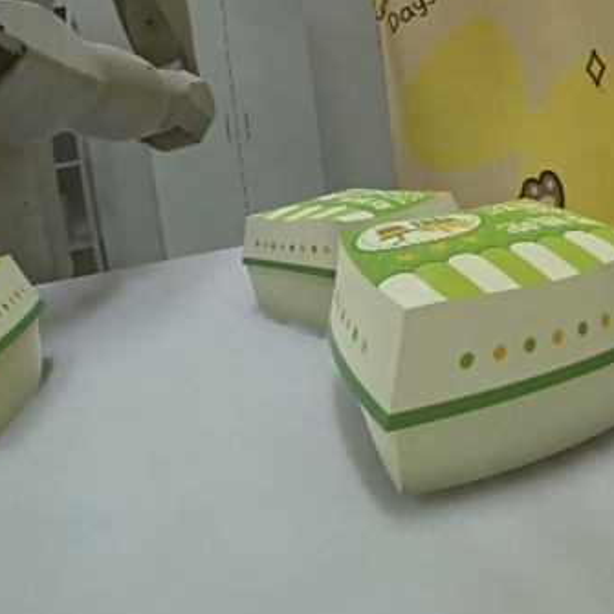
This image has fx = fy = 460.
Which has the larger depth value, pixel (54, 382) or pixel (164, 28)?
Answer: Pixel (164, 28)
Estimate the distance from the camera to pixel (270, 438).
Answer: Approx. 184 millimeters
Judging from the image, how far is pixel (54, 382) from pixel (341, 319)?
Answer: Approx. 181 millimeters
Estimate the real-world distance between pixel (43, 475) and pixel (270, 438).
Answer: Approx. 96 millimeters
Is the camera more than 42 millimeters away from pixel (429, 611)?
Answer: Yes
Under 300 millimeters from the camera, pixel (341, 319)?
Answer: Yes
From the viewpoint of this shot, is pixel (43, 475) under 82 millimeters away?
Answer: No
What is the depth value of pixel (127, 592)?
Answer: Approx. 111 millimeters
